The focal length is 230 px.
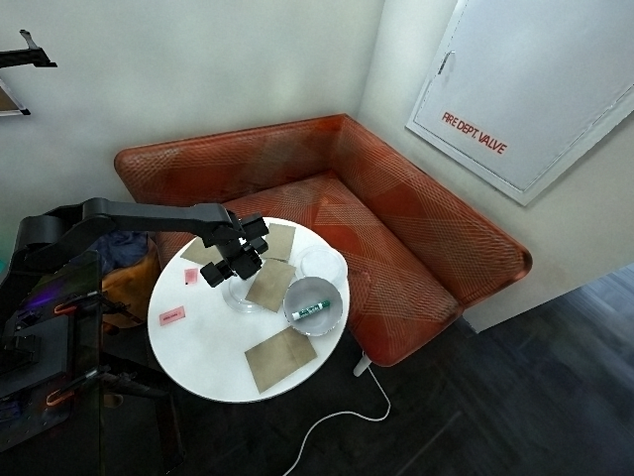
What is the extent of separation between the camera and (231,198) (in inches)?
52.23

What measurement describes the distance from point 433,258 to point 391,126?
2.764 ft

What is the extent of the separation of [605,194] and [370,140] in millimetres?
939

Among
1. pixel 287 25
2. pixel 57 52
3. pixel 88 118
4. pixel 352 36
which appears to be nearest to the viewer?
pixel 57 52

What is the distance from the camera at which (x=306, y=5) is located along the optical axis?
103.5 centimetres

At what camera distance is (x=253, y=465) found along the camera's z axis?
0.970 meters

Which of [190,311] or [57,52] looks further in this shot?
[57,52]

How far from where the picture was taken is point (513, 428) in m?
1.151

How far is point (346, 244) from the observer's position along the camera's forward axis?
1205mm

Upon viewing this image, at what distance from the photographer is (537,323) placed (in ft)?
5.024

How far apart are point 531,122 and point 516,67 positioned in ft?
0.666

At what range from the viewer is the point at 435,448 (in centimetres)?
107.0

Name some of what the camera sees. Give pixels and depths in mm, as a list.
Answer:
- grey bowl (314, 292): 719 mm
- large brown paper (272, 370): 582 mm

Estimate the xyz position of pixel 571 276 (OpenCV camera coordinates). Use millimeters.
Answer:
(996, 150, 887)

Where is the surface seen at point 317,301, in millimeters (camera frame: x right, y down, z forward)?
(2, 200, 708)

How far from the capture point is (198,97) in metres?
1.086

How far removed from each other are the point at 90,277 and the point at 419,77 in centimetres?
157.6

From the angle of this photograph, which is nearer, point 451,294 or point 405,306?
point 405,306
